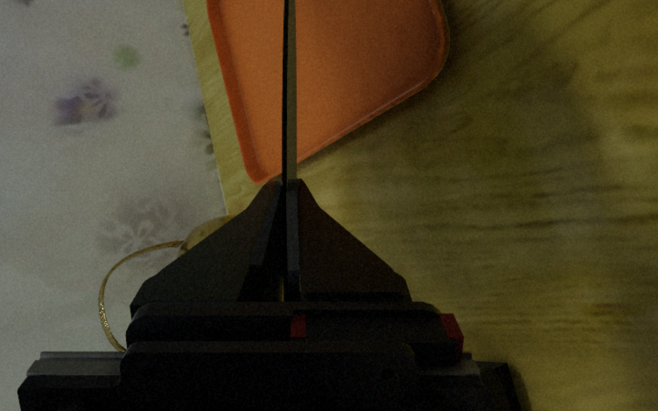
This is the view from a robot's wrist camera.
Q: Which would the camera see as farther away: the black disc seen at x=287, y=3 or the gold teapot seen at x=213, y=226?
A: the gold teapot
Q: Which would the camera see as farther away: the surface at x=529, y=405 or the surface at x=652, y=303?
A: the surface at x=529, y=405
Q: Which would the camera see as farther away: the surface at x=569, y=87 or the surface at x=416, y=41?
A: the surface at x=416, y=41
Q: What's the straight distance from the black disc seen at x=287, y=3 over to the surface at x=532, y=155?
A: roughly 0.16 metres
Q: Tell me the distance from the viewpoint to the surface at x=565, y=410.
A: roughly 0.30 metres
Q: Estimate, in the real 3D scene, the distance from the gold teapot seen at x=213, y=226 to the surface at x=416, y=41.
A: roughly 0.28 metres
Q: How far is the surface at x=608, y=214 from me, looking through this camera?
A: roughly 0.25 metres
